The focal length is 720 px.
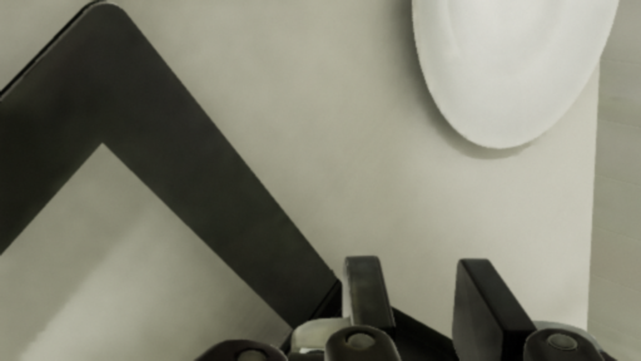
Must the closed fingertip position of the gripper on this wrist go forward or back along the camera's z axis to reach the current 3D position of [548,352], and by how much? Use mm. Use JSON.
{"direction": "back", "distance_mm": 49}

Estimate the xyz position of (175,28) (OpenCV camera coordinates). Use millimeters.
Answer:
(-49, -51, 244)

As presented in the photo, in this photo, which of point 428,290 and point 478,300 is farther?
point 428,290

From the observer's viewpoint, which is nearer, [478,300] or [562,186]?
[478,300]

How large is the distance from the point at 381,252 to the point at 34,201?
0.201m

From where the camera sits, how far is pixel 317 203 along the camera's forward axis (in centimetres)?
31.0

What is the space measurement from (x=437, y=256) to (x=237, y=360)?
273mm

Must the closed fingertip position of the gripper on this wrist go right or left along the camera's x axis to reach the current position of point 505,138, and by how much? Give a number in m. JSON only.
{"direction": "right", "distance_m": 0.071}

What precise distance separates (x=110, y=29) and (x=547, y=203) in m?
0.330

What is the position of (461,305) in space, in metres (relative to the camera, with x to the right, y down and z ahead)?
(0.031, 0.028, 0.162)

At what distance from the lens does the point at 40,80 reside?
164 millimetres

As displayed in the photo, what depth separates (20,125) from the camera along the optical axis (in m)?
0.164

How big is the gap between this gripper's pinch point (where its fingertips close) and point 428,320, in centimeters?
22.7

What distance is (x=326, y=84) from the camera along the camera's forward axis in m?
0.296

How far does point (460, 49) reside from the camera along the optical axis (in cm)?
33.9

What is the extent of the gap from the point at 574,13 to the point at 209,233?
264 millimetres

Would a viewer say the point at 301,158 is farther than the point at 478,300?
Yes

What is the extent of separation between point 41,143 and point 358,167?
172 millimetres

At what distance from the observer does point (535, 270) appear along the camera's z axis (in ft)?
1.476

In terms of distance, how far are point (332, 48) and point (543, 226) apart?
0.708ft

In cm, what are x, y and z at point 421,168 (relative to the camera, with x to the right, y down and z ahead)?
(4.9, -0.6, 35.0)

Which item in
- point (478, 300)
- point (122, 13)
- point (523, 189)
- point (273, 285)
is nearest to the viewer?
point (478, 300)

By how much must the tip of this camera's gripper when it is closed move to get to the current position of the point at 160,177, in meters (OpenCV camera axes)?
(-0.065, -0.028, 0.030)

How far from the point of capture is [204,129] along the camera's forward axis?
204 millimetres

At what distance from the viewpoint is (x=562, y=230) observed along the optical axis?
0.460 metres

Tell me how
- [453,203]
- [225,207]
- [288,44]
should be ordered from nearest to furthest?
[225,207] → [288,44] → [453,203]

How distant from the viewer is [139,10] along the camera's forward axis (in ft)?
0.768
